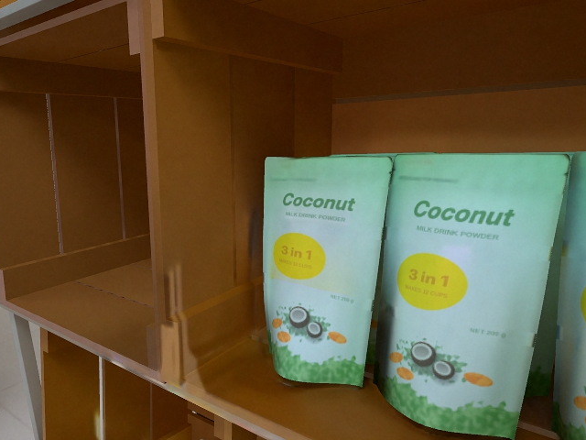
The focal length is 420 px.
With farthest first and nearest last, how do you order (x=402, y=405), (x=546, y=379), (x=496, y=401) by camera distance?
(x=546, y=379) > (x=402, y=405) > (x=496, y=401)

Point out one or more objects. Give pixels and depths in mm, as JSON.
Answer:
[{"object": "mint green pouch", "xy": [311, 332], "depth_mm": 426}]

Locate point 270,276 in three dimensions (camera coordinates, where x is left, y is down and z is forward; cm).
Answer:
(2.5, 6.3, 47.1)

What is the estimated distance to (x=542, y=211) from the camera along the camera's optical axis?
0.333 m

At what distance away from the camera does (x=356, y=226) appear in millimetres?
419

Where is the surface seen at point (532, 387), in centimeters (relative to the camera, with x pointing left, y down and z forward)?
(-22.2, 15.5, 39.7)

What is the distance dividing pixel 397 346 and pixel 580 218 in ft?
0.600

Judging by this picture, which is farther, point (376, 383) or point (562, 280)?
point (376, 383)

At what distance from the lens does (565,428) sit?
0.339m

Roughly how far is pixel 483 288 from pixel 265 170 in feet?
0.864

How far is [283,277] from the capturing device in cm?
44.9

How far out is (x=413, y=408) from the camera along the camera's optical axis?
0.363 metres

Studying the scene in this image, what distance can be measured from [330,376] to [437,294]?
0.137 meters

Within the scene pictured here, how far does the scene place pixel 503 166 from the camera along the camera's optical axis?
35.8 centimetres

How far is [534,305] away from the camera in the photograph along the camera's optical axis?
0.332 metres

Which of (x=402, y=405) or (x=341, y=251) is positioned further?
(x=341, y=251)

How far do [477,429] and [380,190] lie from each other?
0.220 metres

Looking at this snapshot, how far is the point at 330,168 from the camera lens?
1.463 ft
